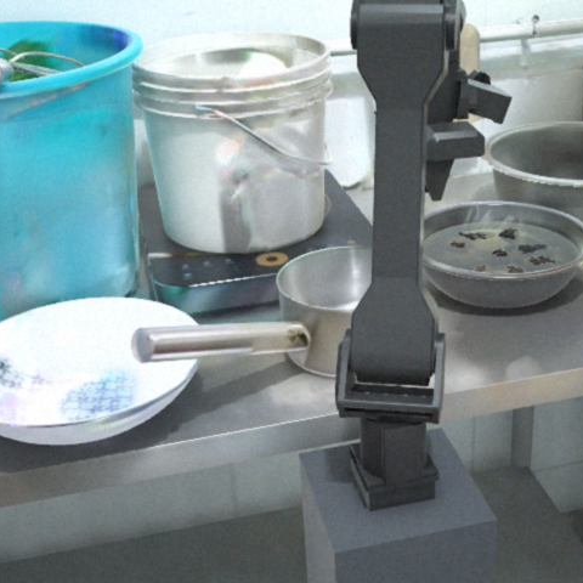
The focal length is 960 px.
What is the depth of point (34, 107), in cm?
97.3
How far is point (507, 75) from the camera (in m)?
1.499
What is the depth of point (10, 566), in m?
1.555
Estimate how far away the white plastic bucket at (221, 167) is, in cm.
117.2
